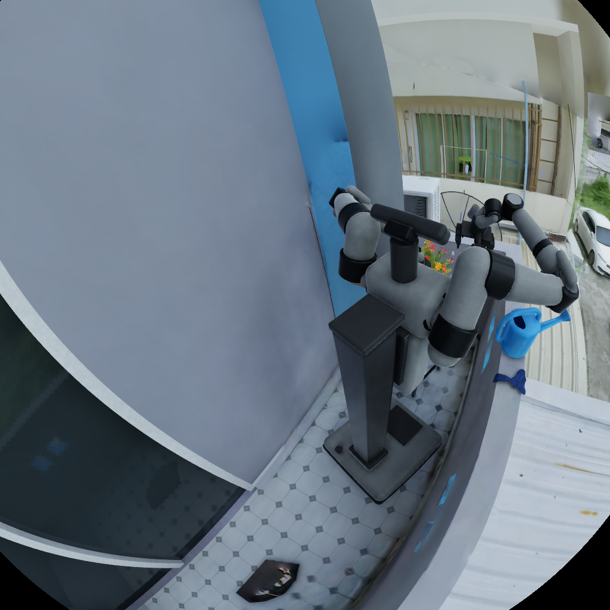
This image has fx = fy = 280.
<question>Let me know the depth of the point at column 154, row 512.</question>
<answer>821 mm</answer>
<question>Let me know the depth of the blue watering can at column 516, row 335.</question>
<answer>727 mm</answer>
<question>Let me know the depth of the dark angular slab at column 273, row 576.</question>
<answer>937 mm</answer>
